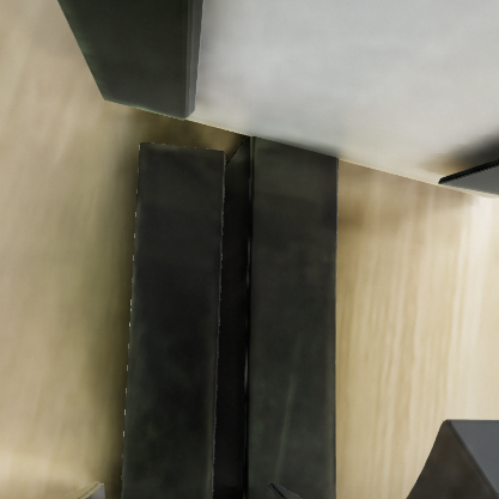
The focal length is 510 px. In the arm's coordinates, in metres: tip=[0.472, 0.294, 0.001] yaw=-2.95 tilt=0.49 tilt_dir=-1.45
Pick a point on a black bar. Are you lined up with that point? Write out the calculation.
Black bar: pixel (192, 411)
Going straight down, the gripper lands at: (185, 478)
Offset right in the image ≈ 0.002 m
Offset up in the image ≈ 0.024 m
Image right, in the arm's axes = (cos(yaw), sin(yaw)) = (cos(-2.95), sin(-2.95)) = (-0.982, -0.190)
Image up, in the arm's axes = (-sin(yaw), cos(yaw)) = (0.190, -0.982)
Move = offset right * image right + offset up * image up = 0.002 * (-0.982, -0.190) + 0.024 * (0.190, -0.982) = (0.003, -0.024) m
Target = tip + move = (0.472, 0.294) + (0.003, -0.024) = (0.475, 0.270) m
Length of the move = sqrt(0.003^2 + (-0.024)^2) = 0.024 m
Lined up (within 0.02 m)? 0.024 >= 0.02, so no
